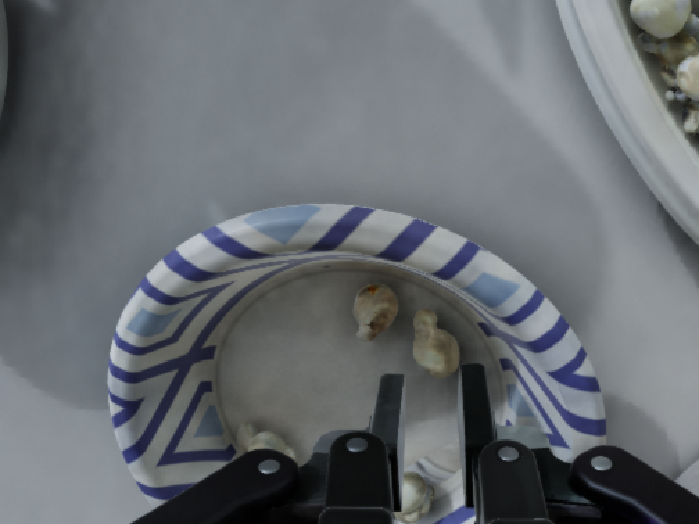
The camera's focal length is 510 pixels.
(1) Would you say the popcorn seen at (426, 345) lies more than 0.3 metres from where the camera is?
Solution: No
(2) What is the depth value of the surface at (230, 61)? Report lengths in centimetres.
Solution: 14.2 centimetres
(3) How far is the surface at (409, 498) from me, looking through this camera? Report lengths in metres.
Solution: 0.161 metres
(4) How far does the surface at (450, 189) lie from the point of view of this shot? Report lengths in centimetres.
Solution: 14.5 centimetres
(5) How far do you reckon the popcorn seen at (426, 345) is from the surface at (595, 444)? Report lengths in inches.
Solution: 2.2 inches
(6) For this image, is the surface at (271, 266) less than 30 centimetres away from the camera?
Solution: Yes
